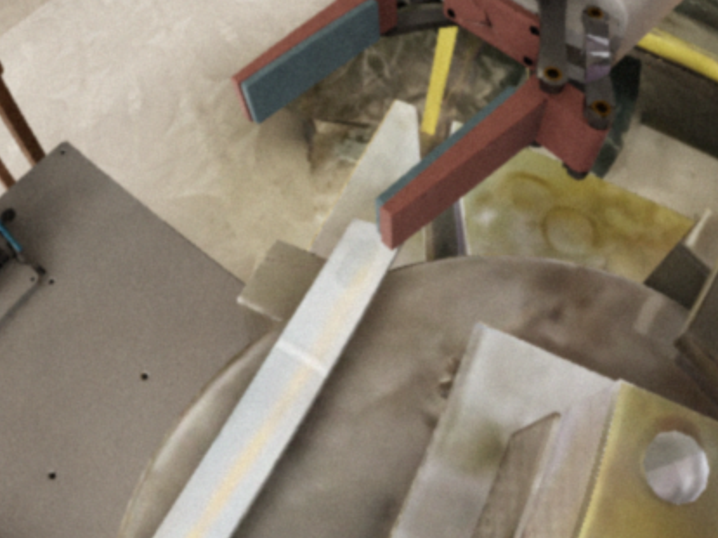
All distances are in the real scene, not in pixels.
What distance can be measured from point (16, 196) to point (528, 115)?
2.929ft

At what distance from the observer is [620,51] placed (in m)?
0.18

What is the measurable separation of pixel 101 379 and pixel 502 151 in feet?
2.16

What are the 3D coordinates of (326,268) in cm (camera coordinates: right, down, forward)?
(-1.1, 0.0, 18.6)

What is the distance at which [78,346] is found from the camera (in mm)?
682

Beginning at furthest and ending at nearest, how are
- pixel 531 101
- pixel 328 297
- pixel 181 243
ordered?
pixel 181 243, pixel 328 297, pixel 531 101

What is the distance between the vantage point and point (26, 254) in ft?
2.43

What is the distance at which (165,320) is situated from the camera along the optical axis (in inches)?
27.93

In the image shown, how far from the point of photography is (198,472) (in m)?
0.15

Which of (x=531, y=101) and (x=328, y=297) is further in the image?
(x=328, y=297)

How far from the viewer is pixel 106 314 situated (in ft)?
2.32

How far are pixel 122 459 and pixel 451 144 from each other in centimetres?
63.0

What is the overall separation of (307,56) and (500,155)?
7.2cm

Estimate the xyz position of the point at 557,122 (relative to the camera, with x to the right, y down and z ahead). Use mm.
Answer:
(62, -44, 159)

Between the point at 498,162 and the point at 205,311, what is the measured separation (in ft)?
2.02

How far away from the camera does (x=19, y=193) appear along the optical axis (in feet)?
2.60

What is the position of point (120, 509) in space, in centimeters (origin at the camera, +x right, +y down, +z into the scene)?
(-28.5, 30.1, 58.8)

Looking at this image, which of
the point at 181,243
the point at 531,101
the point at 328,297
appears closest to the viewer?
the point at 531,101

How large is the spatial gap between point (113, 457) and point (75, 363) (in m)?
0.14

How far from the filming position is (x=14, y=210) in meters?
0.78

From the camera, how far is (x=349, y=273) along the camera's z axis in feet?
0.60

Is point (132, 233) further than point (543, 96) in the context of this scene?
Yes

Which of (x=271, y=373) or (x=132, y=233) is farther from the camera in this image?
(x=132, y=233)
